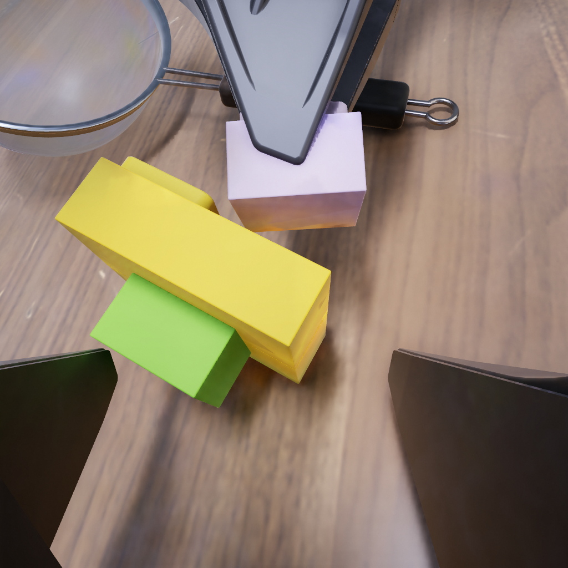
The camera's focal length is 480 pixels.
The yellow block at 132,212 has a depth from the camera of 112 mm.
From the camera's viewpoint, the farther of the spot at 437,189 and the pale lavender block at 266,191 is the spot at 437,189.
Of the spot at 386,495 and the spot at 143,153, the one in front from the camera's view is the spot at 386,495.
Relative to the camera, the spot at 251,77 sits at a depth of 110 mm.
Measured point to point, the spot at 16,212 and the yellow block at 132,212 are 186 mm apart.
Checking the spot at 295,304 against the spot at 528,351, the one with less depth is the spot at 295,304.
The direct distance between the pale lavender block at 266,191 and the spot at 528,351 works out to 97 mm.
